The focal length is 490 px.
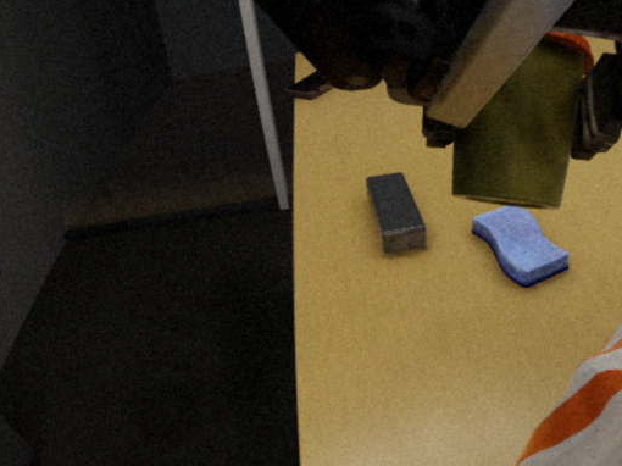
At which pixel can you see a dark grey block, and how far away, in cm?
[396,227], 53.2 cm

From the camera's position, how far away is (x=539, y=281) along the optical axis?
46.6 cm

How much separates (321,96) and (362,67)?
890mm

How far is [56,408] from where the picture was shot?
1.664 meters

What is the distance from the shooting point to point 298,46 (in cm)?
10.1

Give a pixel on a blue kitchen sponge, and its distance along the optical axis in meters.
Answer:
(512,240), 0.497 meters

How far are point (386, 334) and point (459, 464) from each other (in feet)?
0.494

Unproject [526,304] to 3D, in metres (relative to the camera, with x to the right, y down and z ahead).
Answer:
(0.214, 0.073, 0.451)

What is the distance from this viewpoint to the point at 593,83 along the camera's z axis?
126 millimetres

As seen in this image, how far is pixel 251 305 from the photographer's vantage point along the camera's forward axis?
199.0 cm

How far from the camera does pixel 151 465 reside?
143.2cm

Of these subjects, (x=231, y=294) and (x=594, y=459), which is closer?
(x=594, y=459)

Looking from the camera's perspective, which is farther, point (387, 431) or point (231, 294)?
point (231, 294)

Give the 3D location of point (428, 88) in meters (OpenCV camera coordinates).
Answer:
(0.028, -0.035, 0.111)

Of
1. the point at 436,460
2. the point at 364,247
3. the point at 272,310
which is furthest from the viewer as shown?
the point at 272,310

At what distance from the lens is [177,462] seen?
4.700ft

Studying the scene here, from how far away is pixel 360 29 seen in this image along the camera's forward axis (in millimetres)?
111

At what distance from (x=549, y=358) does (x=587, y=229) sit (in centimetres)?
20.9

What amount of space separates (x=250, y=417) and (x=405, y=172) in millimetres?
1164
